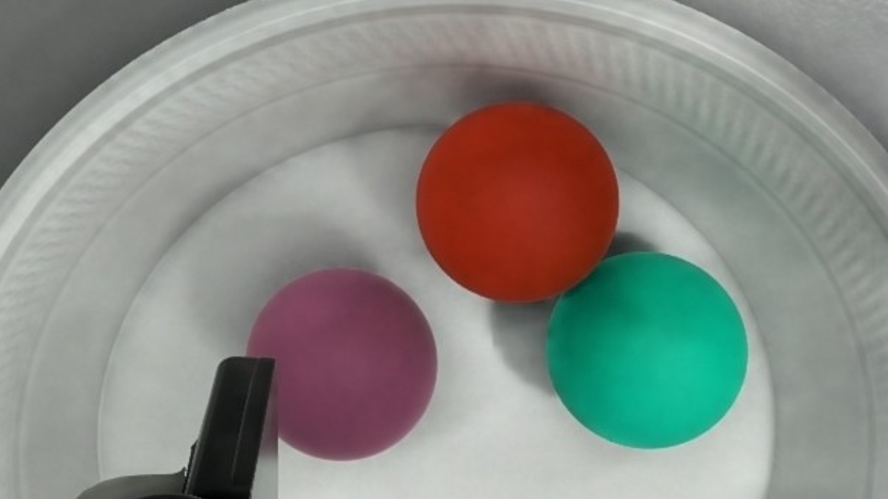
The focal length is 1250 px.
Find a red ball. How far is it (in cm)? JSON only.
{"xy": [545, 191], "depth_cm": 22.9}
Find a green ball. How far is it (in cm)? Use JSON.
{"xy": [628, 355], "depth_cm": 23.8}
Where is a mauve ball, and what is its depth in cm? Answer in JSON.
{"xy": [335, 319], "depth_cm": 24.3}
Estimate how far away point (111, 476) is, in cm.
29.1
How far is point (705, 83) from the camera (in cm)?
24.0
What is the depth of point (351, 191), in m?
0.27
